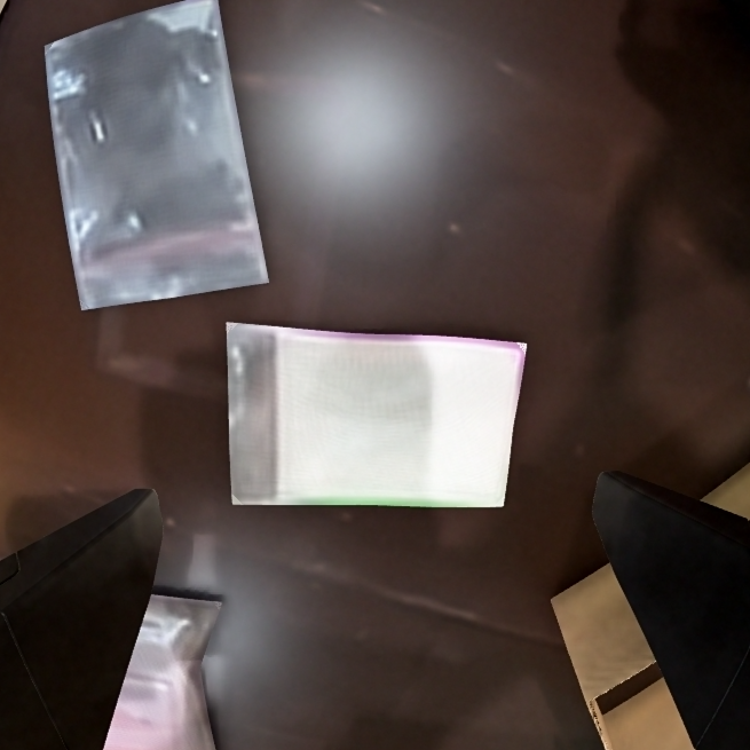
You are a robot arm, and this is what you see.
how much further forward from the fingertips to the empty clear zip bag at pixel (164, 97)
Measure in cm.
Roughly 4.7 centimetres

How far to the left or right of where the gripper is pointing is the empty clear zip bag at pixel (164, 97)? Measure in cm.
Left 5.1 centimetres

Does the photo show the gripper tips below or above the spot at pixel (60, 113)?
Below

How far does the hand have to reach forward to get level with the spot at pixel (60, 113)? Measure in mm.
Roughly 48 millimetres

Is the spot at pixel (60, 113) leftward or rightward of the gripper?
Left

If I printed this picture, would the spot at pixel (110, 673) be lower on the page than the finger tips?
Yes

